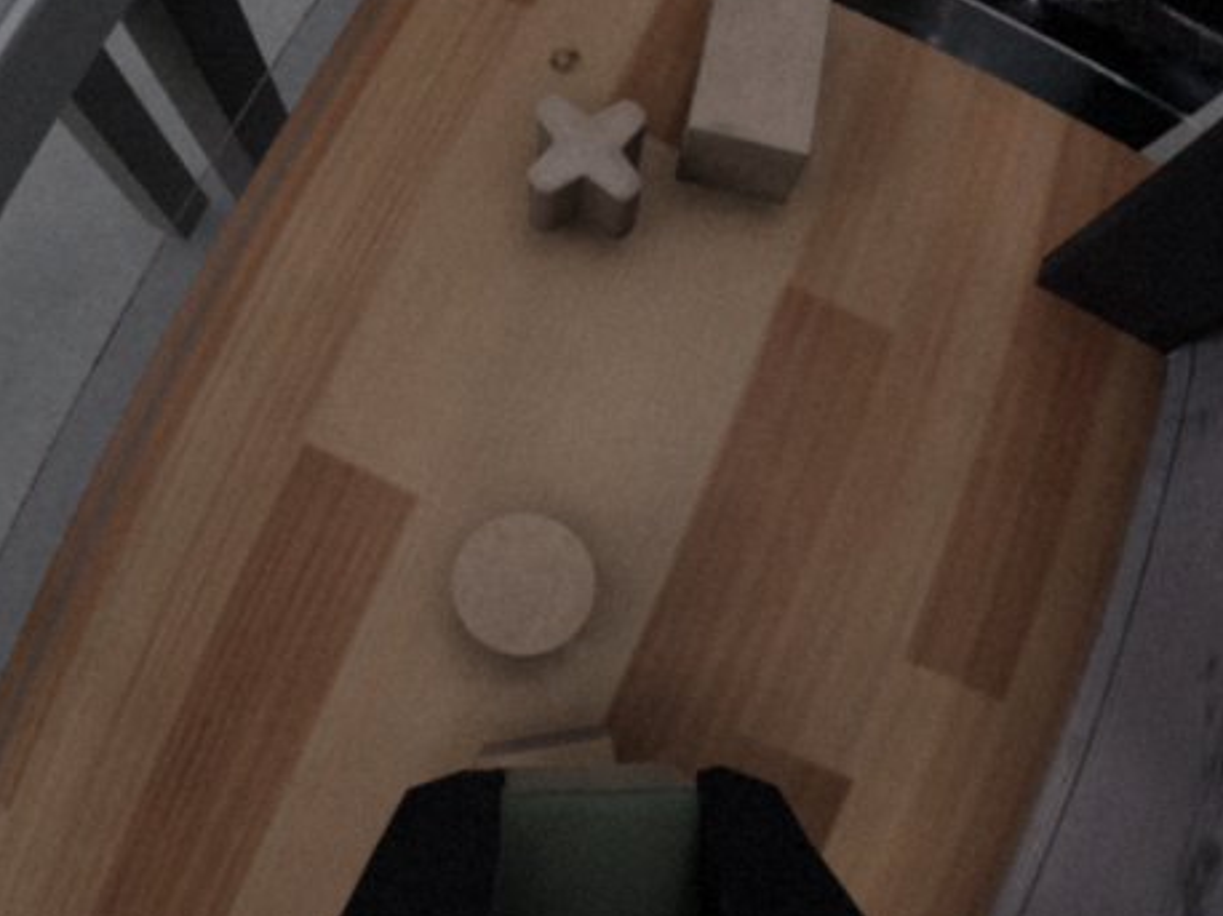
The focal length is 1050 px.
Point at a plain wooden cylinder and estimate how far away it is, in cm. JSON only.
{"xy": [540, 588], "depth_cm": 20.3}
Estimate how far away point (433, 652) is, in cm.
22.7
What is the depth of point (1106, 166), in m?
0.256
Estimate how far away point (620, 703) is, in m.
0.225
